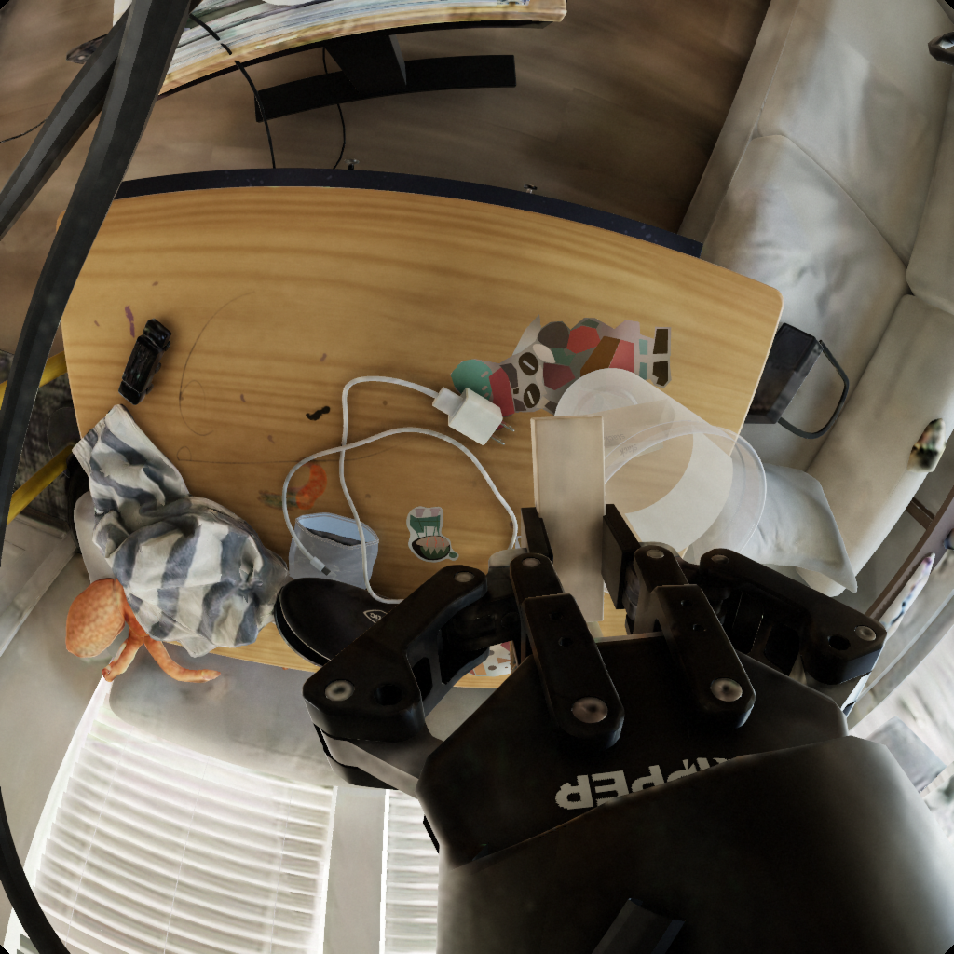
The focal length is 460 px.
Query: What offset, measured in the gripper's frame, separates the fingertips from the white charging cable near x=443, y=397? (in centimetres)
Result: Roughly 5.8 centimetres left, 2.2 centimetres up and 16.0 centimetres forward.
Query: What offset, measured in the gripper's frame, separates the fingertips from the black toy vehicle near x=145, y=353? (in centimetres)
Result: Roughly 28.5 centimetres left, 7.0 centimetres up and 13.6 centimetres forward.
Query: What offset, measured in the gripper's frame, separates the fingertips from the grey striped cloth near x=163, y=538? (in centimetres)
Result: Roughly 28.2 centimetres left, 7.3 centimetres down and 11.4 centimetres forward.
